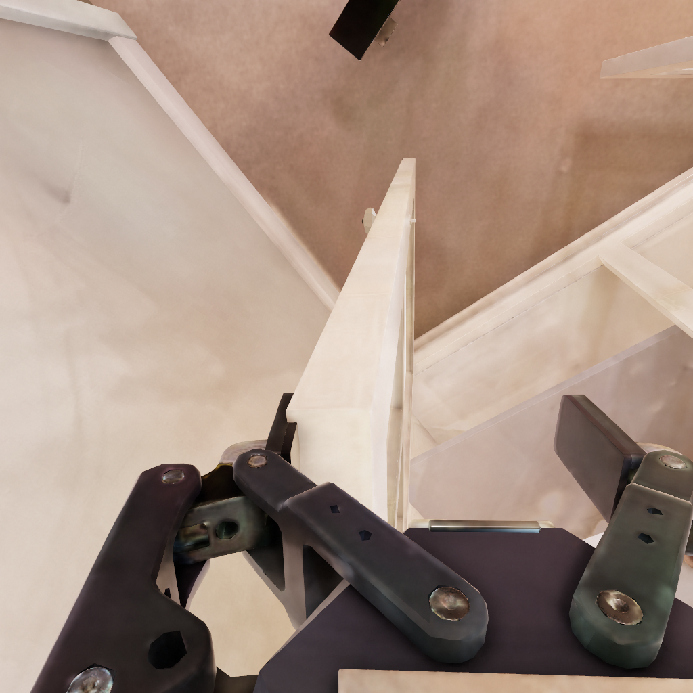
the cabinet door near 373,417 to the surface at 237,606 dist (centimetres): 42.9
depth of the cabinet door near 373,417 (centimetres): 13.8
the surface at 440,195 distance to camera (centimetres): 101.8
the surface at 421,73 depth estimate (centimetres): 92.5
